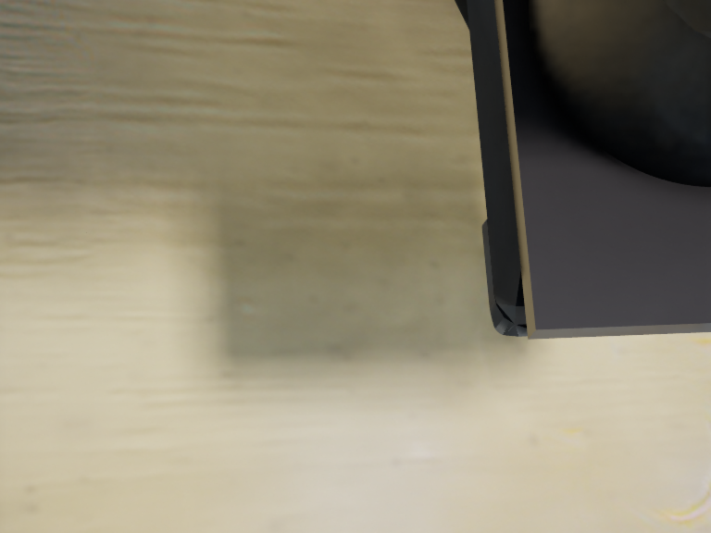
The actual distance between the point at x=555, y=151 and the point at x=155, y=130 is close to 4.5 in.
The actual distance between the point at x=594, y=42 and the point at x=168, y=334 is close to 5.1 in.
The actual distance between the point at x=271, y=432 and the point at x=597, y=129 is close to 4.5 in.
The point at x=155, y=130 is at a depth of 18.6 in.
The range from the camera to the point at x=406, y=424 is 19.0 in.
